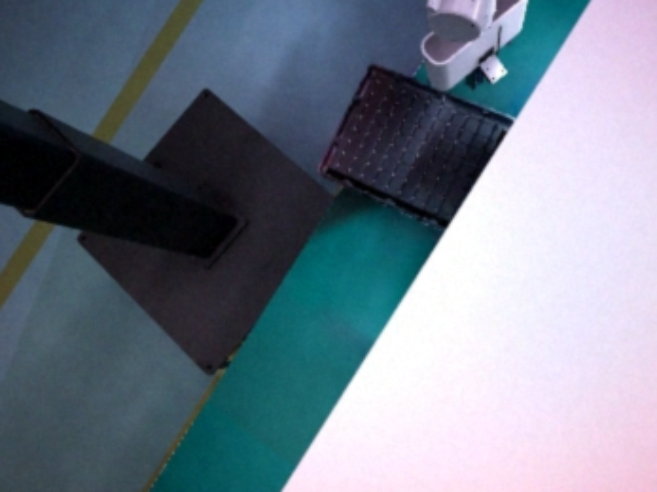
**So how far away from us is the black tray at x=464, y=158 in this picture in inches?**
34.4

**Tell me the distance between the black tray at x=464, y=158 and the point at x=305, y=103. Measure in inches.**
39.8

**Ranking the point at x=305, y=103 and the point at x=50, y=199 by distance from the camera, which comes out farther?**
point at x=305, y=103

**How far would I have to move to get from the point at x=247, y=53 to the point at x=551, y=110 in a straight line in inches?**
65.1

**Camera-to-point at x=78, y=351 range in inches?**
73.9

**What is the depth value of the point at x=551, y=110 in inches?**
14.9

